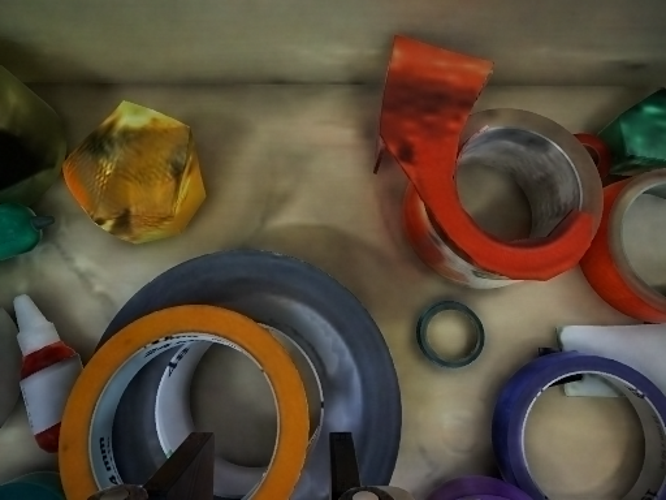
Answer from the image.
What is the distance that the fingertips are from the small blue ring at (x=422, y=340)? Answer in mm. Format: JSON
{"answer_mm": 135}
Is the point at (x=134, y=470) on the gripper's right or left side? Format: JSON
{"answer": "left"}
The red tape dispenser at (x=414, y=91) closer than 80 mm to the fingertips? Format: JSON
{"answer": false}
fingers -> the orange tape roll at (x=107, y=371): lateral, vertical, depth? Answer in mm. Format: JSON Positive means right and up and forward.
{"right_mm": -79, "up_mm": 16, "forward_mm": 52}
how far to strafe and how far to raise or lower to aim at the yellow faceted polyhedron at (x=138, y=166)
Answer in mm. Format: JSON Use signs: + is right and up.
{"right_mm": -85, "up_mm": 115}
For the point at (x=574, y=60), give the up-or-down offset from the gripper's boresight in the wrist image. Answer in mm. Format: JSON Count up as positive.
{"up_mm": 190}
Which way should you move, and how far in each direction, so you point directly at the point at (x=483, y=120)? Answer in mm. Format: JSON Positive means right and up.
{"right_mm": 99, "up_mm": 141}
